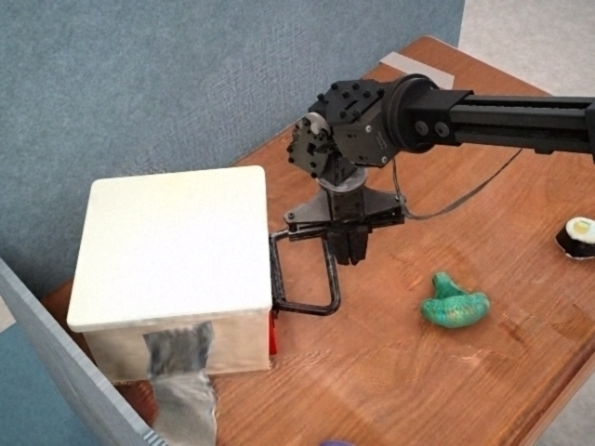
Find the depth of the spot at [357, 367]. 556 millimeters
How far apart are the drawer cabinet at [152, 273] and the green toy broccoli at [456, 306] in real space, point to point? 253 millimeters
For my depth test, please say which of the spot at [298, 56] and the drawer cabinet at [152, 273] is the farther object. the spot at [298, 56]
Who's closer to the camera, the spot at [444, 66] or the green toy broccoli at [456, 306]? the green toy broccoli at [456, 306]
How far does the camera sit from the spot at [440, 330]? 575 millimeters
Estimate how far from the lens the spot at [358, 256] is. 568 millimeters
Give me the depth of the spot at [520, 349]. 559 millimeters
